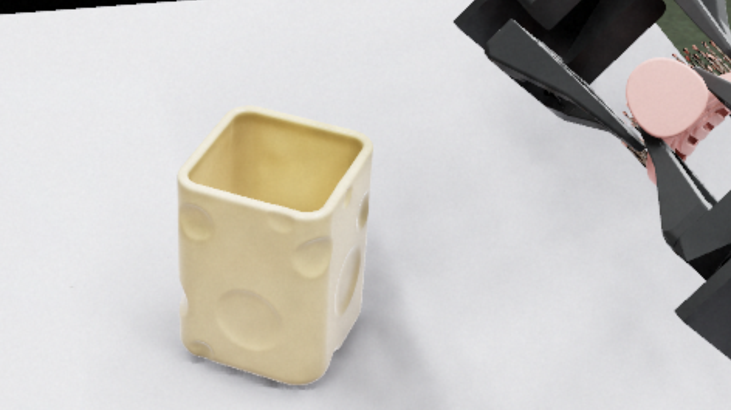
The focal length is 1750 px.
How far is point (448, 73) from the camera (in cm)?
114.3
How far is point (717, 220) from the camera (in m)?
0.637
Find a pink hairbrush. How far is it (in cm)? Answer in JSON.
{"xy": [686, 118], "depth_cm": 68.5}
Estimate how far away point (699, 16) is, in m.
0.738
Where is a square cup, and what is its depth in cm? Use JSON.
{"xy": [240, 290], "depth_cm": 85.3}
